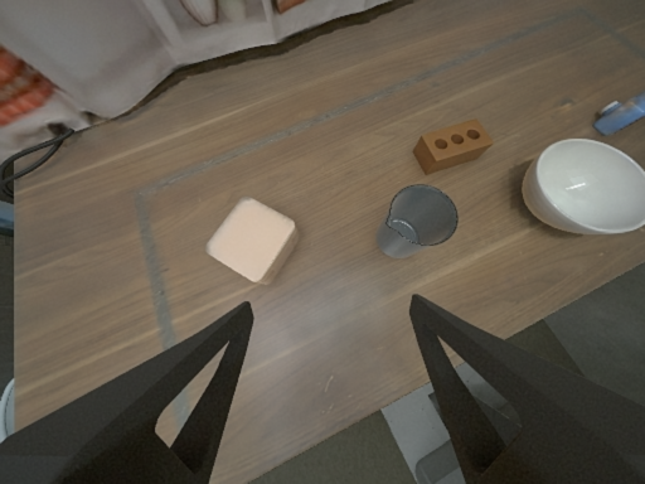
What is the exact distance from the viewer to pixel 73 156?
0.385 meters

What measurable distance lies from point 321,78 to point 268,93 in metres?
0.117

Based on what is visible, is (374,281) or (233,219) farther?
(374,281)

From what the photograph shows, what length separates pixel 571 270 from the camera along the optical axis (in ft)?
0.968

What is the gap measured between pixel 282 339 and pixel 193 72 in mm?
586

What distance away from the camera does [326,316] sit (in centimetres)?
28.8

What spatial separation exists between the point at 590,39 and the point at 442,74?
1.113 feet

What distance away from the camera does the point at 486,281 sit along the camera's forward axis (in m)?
0.295

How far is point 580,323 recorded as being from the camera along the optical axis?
2.989ft

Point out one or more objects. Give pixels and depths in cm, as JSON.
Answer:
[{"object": "brown block", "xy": [441, 150], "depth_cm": 31.6}, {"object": "beige block", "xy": [251, 237], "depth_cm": 26.9}, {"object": "white bowl", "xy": [580, 169], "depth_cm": 30.7}, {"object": "measuring cup", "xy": [411, 218], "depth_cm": 30.7}]

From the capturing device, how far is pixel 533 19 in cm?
45.0

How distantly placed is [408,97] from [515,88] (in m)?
0.214

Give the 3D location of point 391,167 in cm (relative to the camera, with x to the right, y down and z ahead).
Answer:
(12.3, -13.5, 35.5)

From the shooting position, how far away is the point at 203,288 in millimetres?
306

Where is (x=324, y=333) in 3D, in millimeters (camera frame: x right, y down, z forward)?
(3, 131, 282)

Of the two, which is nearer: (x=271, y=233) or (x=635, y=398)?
(x=271, y=233)

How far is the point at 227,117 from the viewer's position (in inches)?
15.72
